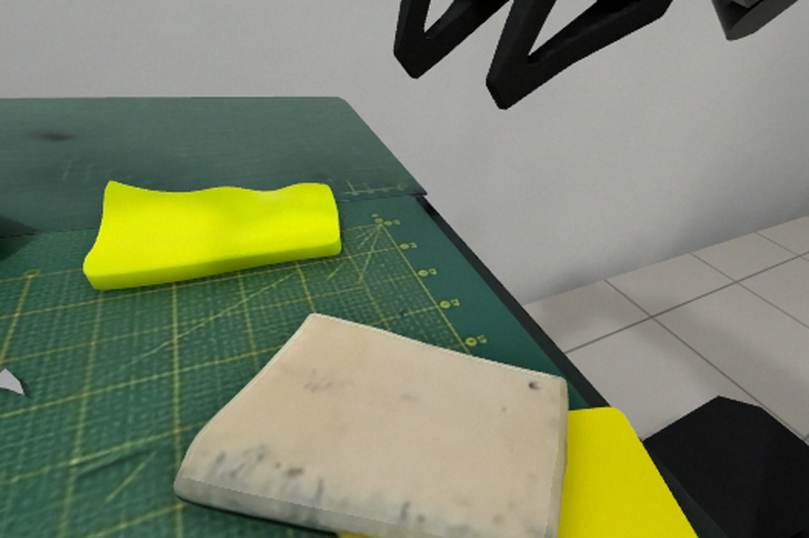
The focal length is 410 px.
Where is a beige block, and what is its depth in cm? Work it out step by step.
Position in the image: (436, 451)
Opposite edges: (227, 402), (562, 486)
Apparent span = √((562 - 227)² + (486 - 402)²) = 345 px
True span ≈ 10.2 cm
Depth = focal length × true span / apparent span = 410 × 10.2 / 345 = 12.1 cm
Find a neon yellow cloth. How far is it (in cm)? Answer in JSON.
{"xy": [173, 248], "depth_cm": 17.8}
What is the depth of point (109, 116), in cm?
30.4
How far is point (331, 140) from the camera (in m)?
0.318
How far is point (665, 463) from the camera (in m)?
0.733
